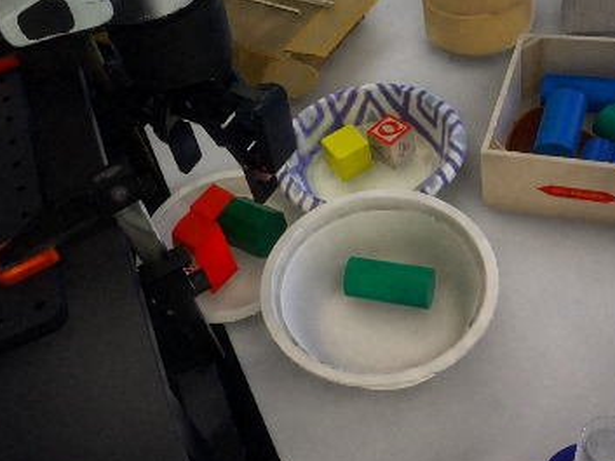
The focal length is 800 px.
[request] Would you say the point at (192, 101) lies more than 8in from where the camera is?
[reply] yes
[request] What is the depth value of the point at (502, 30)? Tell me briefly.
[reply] That's 27.7in.
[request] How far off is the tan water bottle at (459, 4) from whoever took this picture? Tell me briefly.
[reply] Around 27.1in.
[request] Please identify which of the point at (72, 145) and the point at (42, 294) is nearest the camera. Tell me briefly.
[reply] The point at (42, 294) is nearer the lens.
